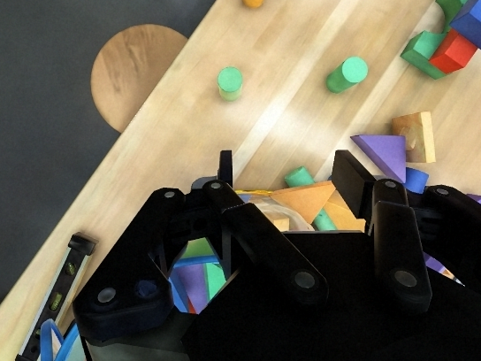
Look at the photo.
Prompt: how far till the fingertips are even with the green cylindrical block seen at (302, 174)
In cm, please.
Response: About 23.9cm, forward only.

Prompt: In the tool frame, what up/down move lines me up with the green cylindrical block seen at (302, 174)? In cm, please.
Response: In the tool frame, the vertical correction needed to align with the green cylindrical block seen at (302, 174) is 14.4cm down.

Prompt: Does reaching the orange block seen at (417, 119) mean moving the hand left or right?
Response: The answer is right.

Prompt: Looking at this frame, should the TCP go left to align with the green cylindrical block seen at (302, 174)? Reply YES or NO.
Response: NO

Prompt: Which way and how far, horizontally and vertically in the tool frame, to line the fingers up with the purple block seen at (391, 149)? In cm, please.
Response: It's 22.3cm to the right and 10.9cm down.

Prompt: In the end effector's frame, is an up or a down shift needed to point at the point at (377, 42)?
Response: For pointing at the point at (377, 42), the required vertical shift in the gripper's own frame is up.

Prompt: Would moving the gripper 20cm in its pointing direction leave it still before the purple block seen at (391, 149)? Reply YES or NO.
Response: YES

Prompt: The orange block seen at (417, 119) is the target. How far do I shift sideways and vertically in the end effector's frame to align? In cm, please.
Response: It's 24.6cm to the right and 5.5cm down in the gripper's frame.

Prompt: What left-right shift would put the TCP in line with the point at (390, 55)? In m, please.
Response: About 0.246m to the right.

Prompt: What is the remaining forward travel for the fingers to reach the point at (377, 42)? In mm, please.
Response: Roughly 366mm.

